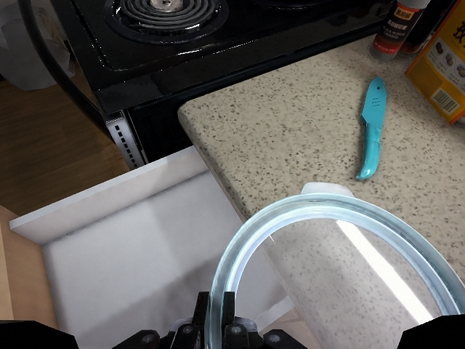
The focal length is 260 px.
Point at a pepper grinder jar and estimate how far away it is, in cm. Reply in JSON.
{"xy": [404, 17], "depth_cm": 37.6}
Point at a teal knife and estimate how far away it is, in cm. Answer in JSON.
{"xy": [370, 145], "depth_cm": 32.5}
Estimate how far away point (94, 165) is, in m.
1.309
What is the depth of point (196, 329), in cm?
13.1
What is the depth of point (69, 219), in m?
0.368
